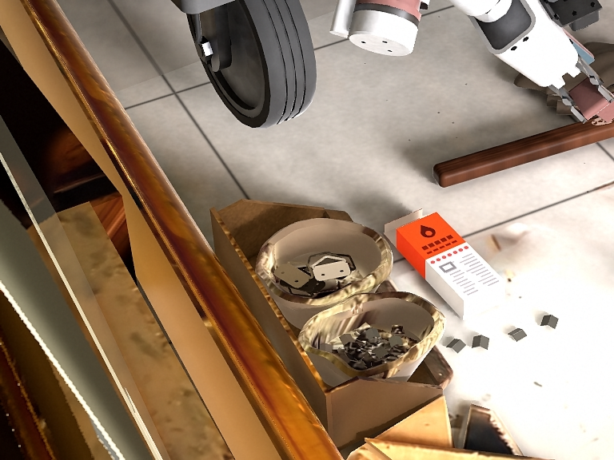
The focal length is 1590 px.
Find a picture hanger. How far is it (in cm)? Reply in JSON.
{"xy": [330, 272], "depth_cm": 123.9}
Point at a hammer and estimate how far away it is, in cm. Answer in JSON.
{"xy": [456, 175], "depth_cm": 135.7}
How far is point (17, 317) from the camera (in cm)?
73.8
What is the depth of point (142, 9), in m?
1.597
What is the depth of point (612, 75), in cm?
144.9
